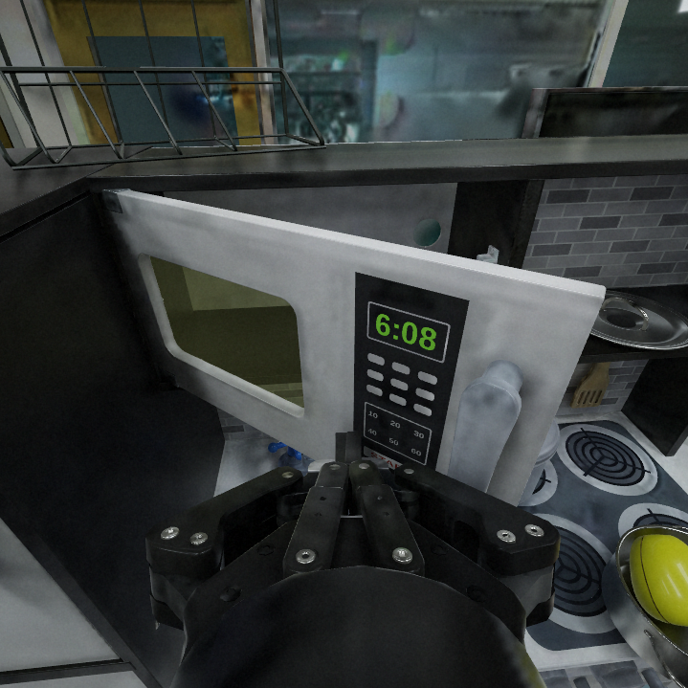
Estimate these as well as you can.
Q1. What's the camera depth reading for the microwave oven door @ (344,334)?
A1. Looks like 183 mm.

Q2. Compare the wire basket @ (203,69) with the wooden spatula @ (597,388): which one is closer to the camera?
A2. Looks like the wire basket.

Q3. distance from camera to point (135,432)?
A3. The depth is 279 mm.

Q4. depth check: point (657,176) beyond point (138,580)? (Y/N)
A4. Y

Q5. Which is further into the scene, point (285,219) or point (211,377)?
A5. Farther: point (285,219)

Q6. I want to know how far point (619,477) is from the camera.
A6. About 491 mm from the camera.

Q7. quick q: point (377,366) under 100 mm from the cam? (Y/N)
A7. N

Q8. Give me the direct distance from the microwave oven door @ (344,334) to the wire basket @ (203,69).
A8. Approximately 234 mm.

